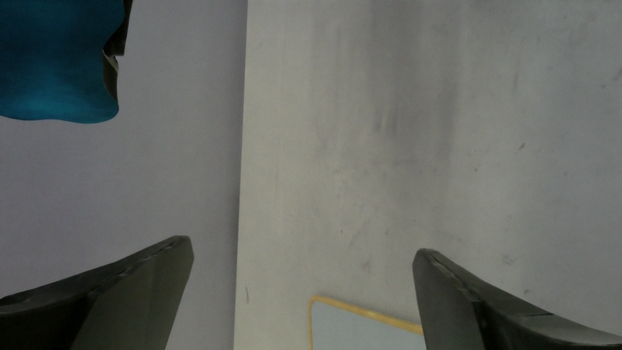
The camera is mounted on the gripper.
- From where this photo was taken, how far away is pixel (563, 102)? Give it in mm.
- about 214 mm
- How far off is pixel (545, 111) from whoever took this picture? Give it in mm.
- about 222 mm
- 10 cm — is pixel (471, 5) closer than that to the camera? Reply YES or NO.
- NO
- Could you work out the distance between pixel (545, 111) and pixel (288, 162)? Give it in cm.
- about 33 cm
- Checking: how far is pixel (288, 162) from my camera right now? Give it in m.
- about 0.51 m
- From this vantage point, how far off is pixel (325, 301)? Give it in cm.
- about 42 cm
